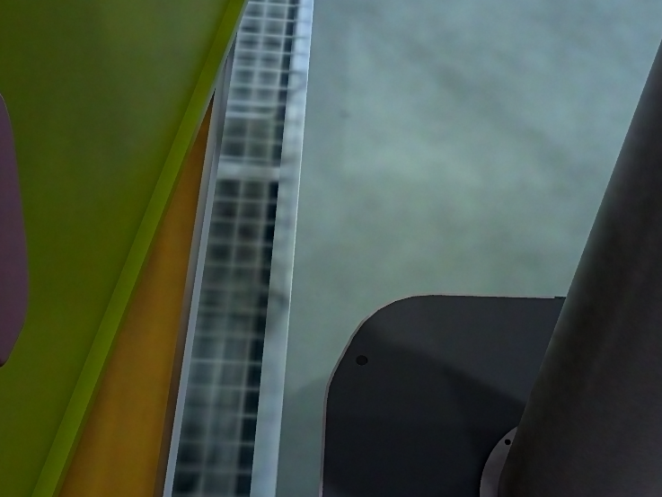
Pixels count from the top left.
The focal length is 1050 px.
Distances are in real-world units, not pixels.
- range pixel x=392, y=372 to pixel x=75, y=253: 80 centimetres
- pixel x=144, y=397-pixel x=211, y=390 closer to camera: pixel x=144, y=397
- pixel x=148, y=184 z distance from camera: 36 centimetres
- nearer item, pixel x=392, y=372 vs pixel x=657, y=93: pixel x=657, y=93
